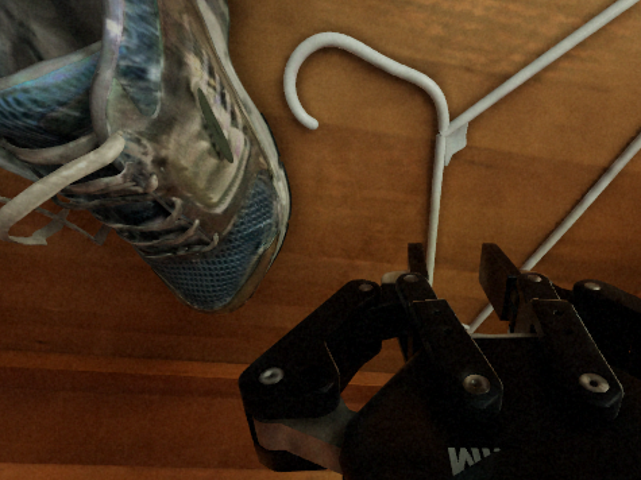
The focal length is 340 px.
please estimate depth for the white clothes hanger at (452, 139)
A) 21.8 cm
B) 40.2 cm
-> A)
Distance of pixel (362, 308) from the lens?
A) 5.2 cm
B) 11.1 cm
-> B)
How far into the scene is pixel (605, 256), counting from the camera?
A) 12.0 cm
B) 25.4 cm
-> B)
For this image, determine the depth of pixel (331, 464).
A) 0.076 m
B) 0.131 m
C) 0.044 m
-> A)
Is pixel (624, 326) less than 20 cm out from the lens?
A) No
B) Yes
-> B)
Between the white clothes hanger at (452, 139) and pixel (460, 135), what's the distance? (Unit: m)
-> 0.006 m.
